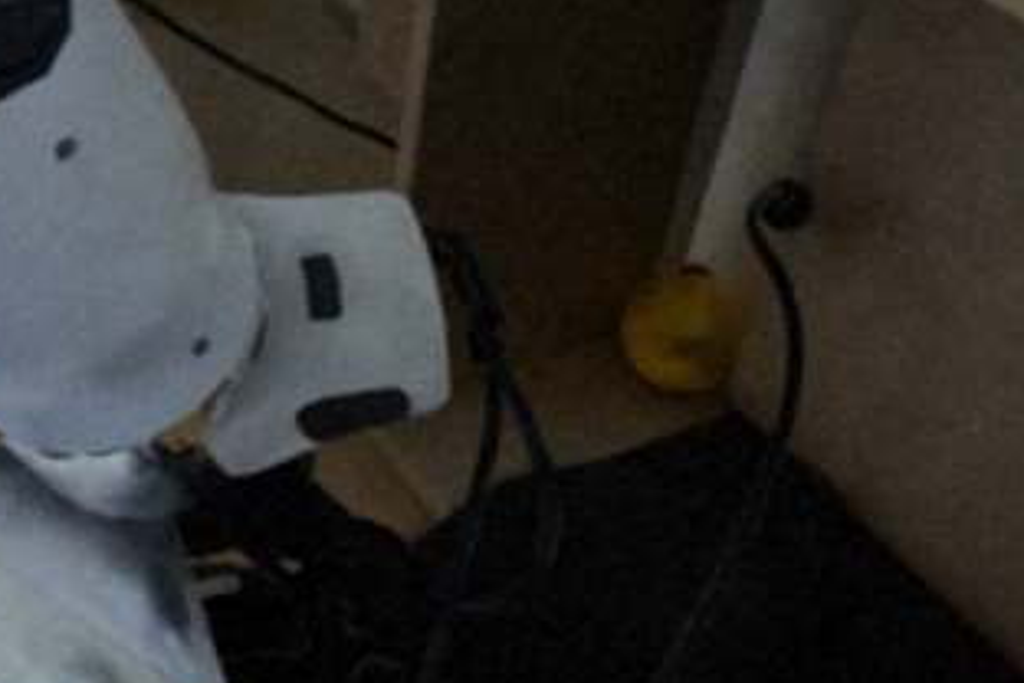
1. Check whether the width of the yellow rubber duck is under 10 cm.
A. Yes
B. No
A
2. Find the distance between the yellow rubber duck and the camera.
A. 331 cm
B. 222 cm
C. 100 cm
D. 149 cm
C
